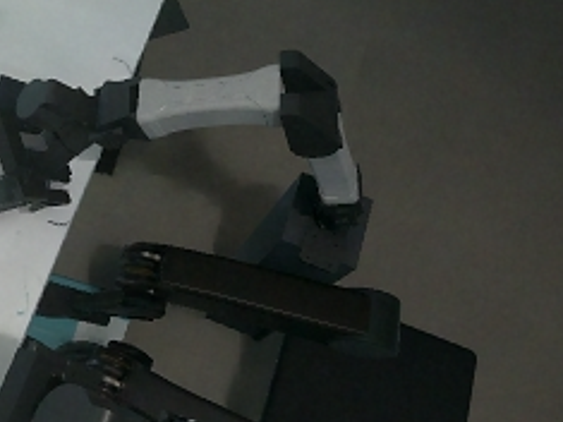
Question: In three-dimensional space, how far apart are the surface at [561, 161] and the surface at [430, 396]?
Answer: 1.21 m.

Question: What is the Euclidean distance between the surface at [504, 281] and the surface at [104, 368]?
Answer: 1.35 m.

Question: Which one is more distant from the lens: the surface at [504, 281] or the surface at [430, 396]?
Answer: The surface at [504, 281].

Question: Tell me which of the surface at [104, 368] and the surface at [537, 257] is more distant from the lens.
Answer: The surface at [537, 257].

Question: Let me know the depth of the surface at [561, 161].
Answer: 2.35 m.

